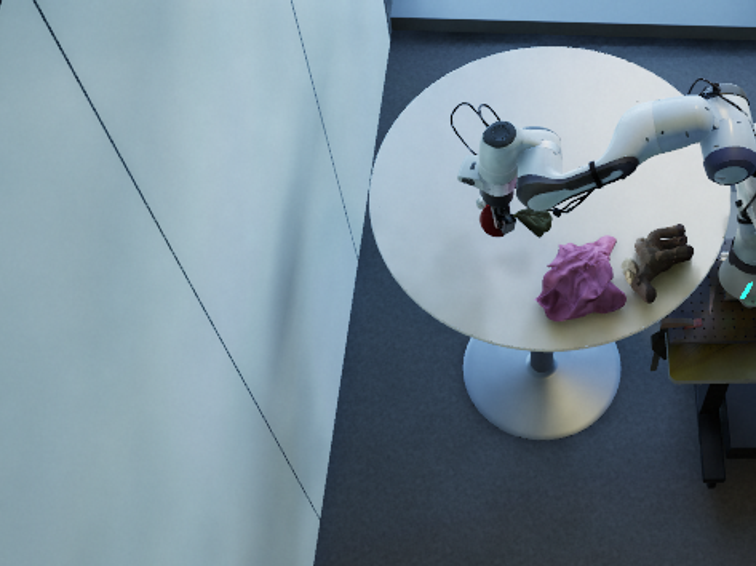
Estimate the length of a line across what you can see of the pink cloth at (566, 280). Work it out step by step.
Physical span ≈ 17.2 cm
Edges: (541, 285), (613, 272)
Apparent span = √((613 − 541)² + (285 − 272)²) = 73 px
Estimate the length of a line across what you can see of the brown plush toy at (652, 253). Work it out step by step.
Physical span ≈ 11.0 cm
Edges: (636, 239), (669, 268)
Apparent span = √((669 − 636)² + (268 − 239)²) = 44 px
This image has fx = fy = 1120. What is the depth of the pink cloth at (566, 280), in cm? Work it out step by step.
Distance from the camera = focal length × physical span ÷ apparent span = 1120 × 17.2 ÷ 73 = 263.9 cm
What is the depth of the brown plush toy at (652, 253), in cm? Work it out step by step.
Distance from the camera = focal length × physical span ÷ apparent span = 1120 × 11.0 ÷ 44 = 280.0 cm
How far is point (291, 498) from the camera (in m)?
3.262
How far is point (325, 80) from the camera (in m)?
3.359
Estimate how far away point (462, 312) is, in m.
2.748
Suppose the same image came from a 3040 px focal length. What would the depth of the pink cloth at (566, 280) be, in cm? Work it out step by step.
Distance from the camera = focal length × physical span ÷ apparent span = 3040 × 17.2 ÷ 73 = 716.3 cm
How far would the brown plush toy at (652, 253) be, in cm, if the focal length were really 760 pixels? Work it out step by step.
Distance from the camera = focal length × physical span ÷ apparent span = 760 × 11.0 ÷ 44 = 190.0 cm
